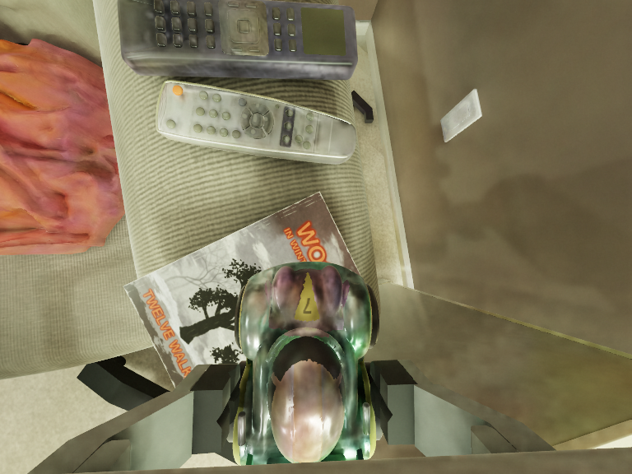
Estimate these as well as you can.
Work out which of the black angular bar at pixel (x=358, y=102) and point (x=316, y=345) is closer to the camera.
Answer: point (x=316, y=345)
please estimate depth for the grey remote control at pixel (x=277, y=119)
Answer: approximately 182 millimetres
I'm trying to tell which is farther from the camera, point (x=469, y=103) or point (x=305, y=222).
Answer: point (x=469, y=103)
What is the distance between the camera and point (x=12, y=12)?
Answer: approximately 355 millimetres
How much farther from the camera is point (x=11, y=416) than point (x=601, y=225)?
Answer: approximately 396 millimetres
